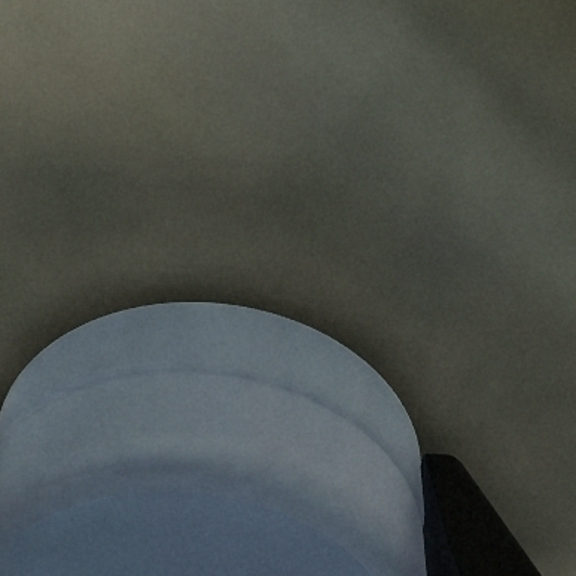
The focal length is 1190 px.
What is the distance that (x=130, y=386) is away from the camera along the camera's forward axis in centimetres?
9.6

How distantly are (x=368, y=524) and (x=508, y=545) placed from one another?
0.011 metres

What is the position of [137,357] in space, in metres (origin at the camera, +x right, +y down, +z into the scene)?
(-0.012, 0.006, 0.098)

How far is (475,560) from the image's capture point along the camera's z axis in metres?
0.090

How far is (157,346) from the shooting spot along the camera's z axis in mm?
99

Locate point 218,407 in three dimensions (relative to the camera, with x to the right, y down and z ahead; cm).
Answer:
(-0.5, 0.9, 9.4)

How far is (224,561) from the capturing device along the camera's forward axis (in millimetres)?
94

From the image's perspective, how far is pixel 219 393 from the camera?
9.5 cm

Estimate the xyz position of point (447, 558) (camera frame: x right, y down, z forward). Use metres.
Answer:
(0.012, 0.021, 0.093)

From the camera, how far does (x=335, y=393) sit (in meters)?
0.100

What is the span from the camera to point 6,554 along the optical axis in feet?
0.311

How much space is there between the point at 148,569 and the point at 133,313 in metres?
0.022

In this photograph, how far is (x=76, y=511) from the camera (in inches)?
3.61

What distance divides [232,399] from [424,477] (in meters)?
0.022

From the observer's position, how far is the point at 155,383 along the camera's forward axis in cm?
9.6
